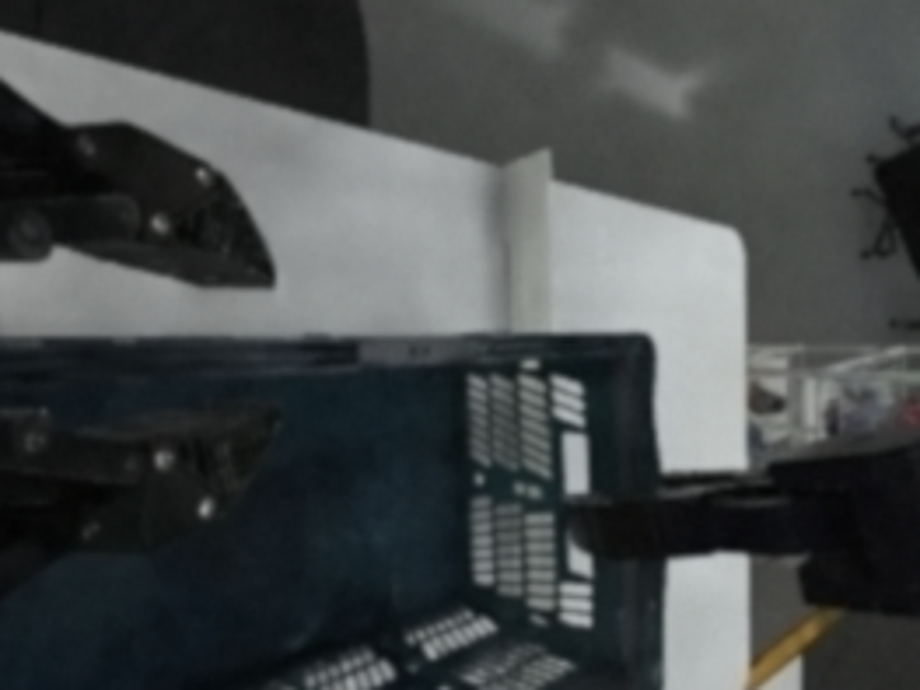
Moving forward 0.4m along where it's aimed, does the hand stay short of the divider bar @ (526, 225)? Answer yes or no. -> No
Does aligning the hand with the divider bar @ (526, 225) involve moving right? Answer yes or no. -> Yes
Looking at the image, how far left or right of the fingertips is pixel (617, 390)? No need to be exact. -> Right by 0.15m
Which way is pixel (480, 649) from the fingertips, left or right, and how far? No need to be exact. -> Right by 0.07m
Where's pixel (435, 250) relative to the claw, left or right? -> Right
How far does the hand have to reach forward to get level with pixel (435, 250)? No need to be exact. -> 0.23m
If I'm looking through this camera, how far away is pixel (480, 649)? No need to be exact. -> 0.35m
tcp to pixel (617, 390) along the approach axis, how far
No need to be exact. -> 0.13m
